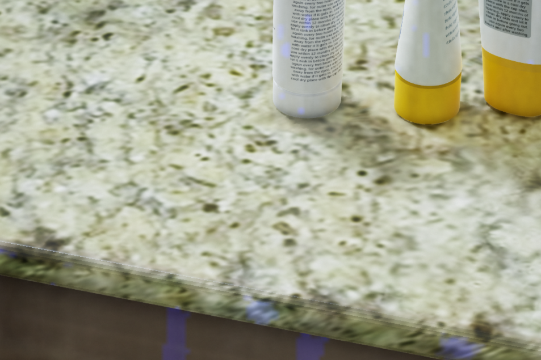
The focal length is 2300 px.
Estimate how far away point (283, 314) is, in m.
1.031
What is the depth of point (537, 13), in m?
1.108
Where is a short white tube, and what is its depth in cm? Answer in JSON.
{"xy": [529, 42], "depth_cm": 111.9}
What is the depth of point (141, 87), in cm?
116.6
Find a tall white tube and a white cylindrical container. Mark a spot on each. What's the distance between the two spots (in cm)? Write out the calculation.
Tall white tube: at (420, 40), depth ≈ 111.2 cm
White cylindrical container: at (311, 93), depth ≈ 113.4 cm
Offset across the image ≈ 5.8 cm
Depth offset = 113.4 − 111.2 = 2.2 cm
Straight-line distance = √(offset across the image² + depth offset²) = √(5.8² + 2.2²) = 6.2 cm
